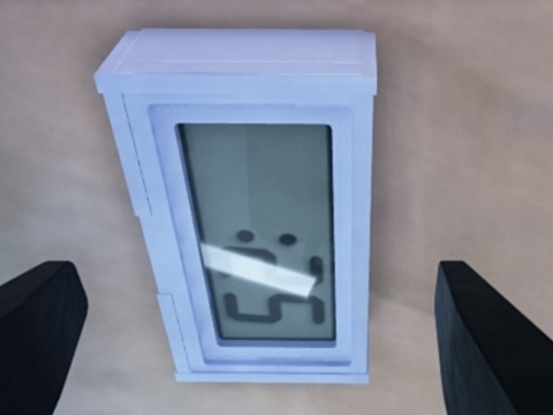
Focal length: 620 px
tool tip to pixel (229, 142):
1.9cm
fingertip-to-pixel (267, 111) distance:
2.4cm
pixel (131, 53) forward distance from tips along the tool axis:
1.1cm
